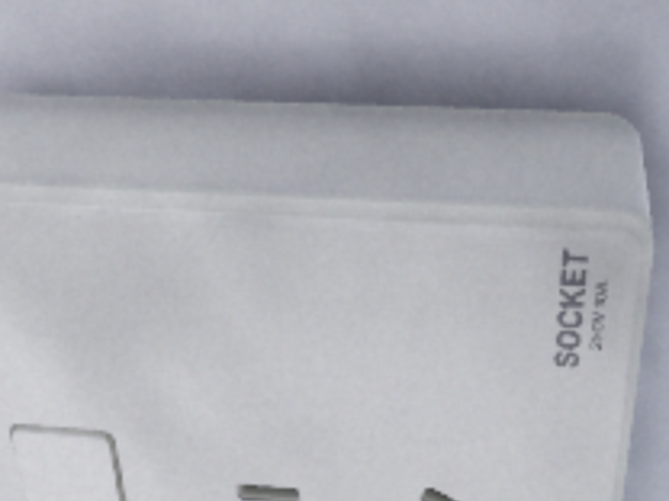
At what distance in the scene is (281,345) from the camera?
0.123 m

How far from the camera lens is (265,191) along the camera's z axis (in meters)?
0.115

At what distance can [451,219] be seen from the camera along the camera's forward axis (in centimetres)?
11.1

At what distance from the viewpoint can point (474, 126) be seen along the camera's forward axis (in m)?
0.126

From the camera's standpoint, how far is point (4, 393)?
134 millimetres

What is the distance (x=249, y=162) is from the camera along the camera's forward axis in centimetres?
12.1

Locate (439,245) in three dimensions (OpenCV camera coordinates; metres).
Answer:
(0.011, -0.001, 0.112)

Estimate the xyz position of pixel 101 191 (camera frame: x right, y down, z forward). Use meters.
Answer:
(-0.026, -0.007, 0.117)

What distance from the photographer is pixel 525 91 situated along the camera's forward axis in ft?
0.421

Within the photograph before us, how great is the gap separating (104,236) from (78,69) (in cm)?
2.9

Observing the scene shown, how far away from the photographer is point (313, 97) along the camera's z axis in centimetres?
13.3

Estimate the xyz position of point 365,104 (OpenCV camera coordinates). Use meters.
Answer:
(0.004, -0.019, 0.133)

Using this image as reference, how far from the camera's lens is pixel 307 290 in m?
0.118
